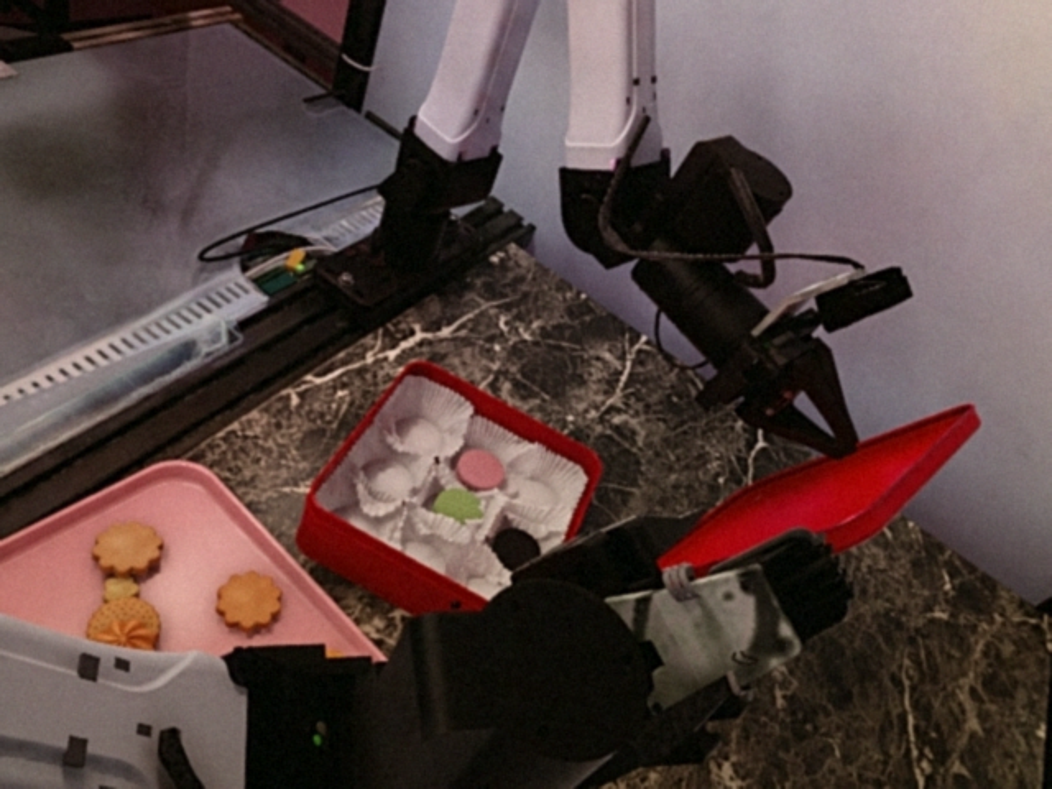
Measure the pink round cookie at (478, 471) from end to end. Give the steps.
Real size ≈ 4.3 cm
Edges: (455, 471), (504, 471)
Apparent size = 504 - 455 = 49 px
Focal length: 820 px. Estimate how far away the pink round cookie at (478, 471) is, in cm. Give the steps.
Depth = focal length × real size / apparent size = 820 × 4.3 / 49 = 72.0 cm
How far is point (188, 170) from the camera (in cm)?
83.9
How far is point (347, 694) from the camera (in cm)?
31.1
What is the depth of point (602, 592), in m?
0.345
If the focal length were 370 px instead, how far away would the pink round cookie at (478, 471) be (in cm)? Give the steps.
Depth = focal length × real size / apparent size = 370 × 4.3 / 49 = 32.5 cm
